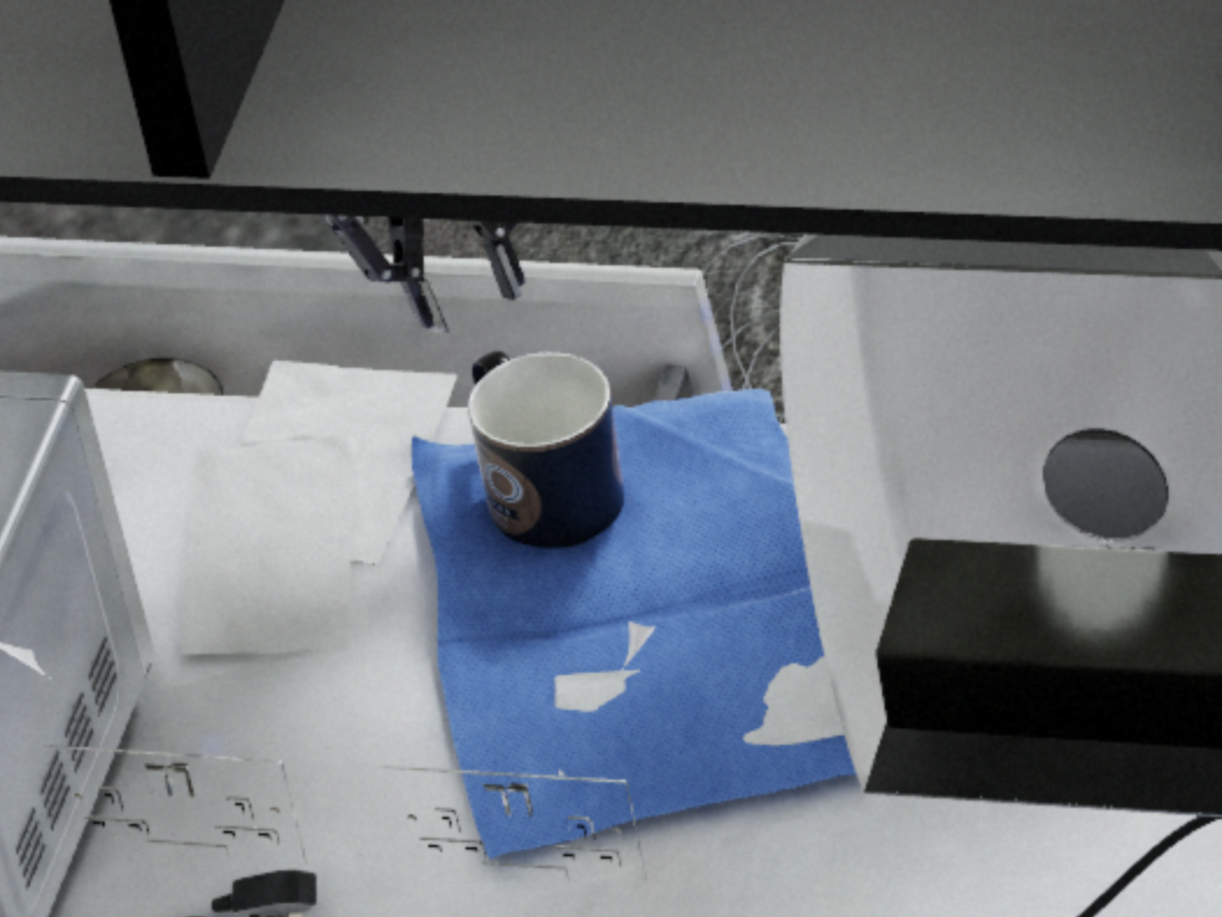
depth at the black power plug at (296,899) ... 4.29 meters.
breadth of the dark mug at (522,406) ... 0.09 meters.
